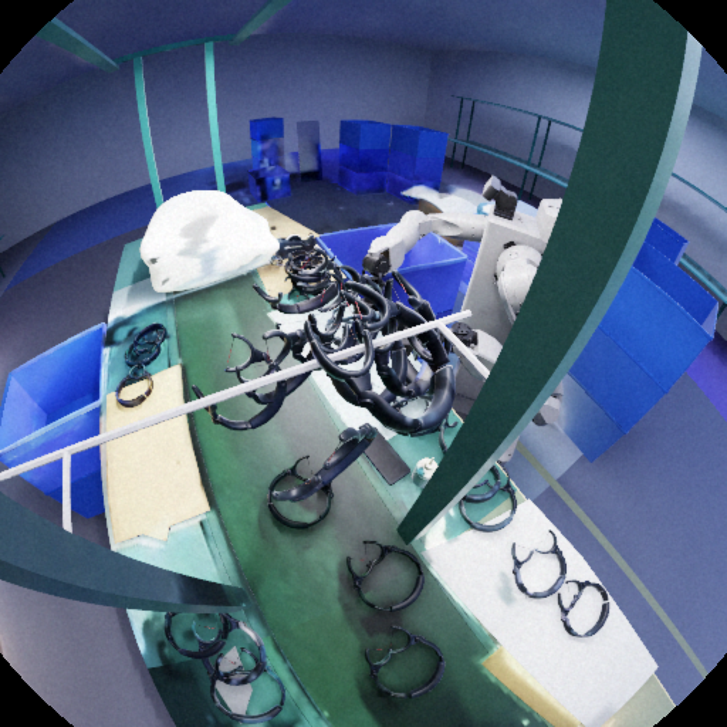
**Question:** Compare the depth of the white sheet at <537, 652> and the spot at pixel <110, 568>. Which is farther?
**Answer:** The white sheet at <537, 652>

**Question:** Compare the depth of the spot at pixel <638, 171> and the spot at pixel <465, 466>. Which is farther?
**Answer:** The spot at pixel <465, 466>

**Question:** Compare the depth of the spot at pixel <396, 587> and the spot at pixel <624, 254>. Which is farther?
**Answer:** The spot at pixel <396, 587>

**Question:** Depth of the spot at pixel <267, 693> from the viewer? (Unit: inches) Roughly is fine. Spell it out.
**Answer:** Sixteen inches

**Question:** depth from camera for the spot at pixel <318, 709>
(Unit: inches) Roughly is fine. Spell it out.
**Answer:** Sixteen inches

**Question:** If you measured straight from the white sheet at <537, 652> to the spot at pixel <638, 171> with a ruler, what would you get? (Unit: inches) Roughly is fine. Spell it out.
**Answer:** Thirty-seven inches

